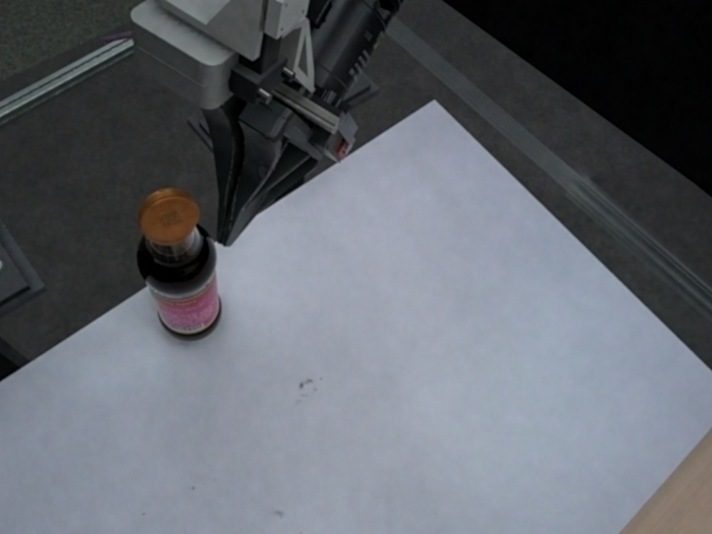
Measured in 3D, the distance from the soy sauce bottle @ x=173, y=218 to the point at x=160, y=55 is 19.5 centimeters.
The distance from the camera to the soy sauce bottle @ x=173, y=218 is 41.1 centimeters.
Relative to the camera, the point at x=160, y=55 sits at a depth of 22.8 centimeters.
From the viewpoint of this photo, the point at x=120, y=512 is 55.6 centimeters away.
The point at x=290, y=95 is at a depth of 28.2 centimeters.
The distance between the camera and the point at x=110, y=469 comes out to 56.9 centimeters.
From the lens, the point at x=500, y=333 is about 69.1 centimeters away.
